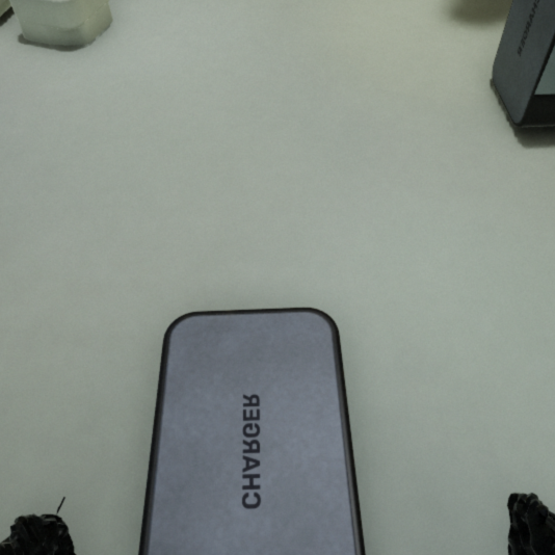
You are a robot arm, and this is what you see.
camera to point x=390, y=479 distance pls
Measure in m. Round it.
0.14 m
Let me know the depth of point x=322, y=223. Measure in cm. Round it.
19 cm
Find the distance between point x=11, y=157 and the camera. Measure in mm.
213 mm
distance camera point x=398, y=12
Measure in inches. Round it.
11 in
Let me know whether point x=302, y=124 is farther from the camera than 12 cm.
yes
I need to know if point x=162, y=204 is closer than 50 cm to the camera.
yes
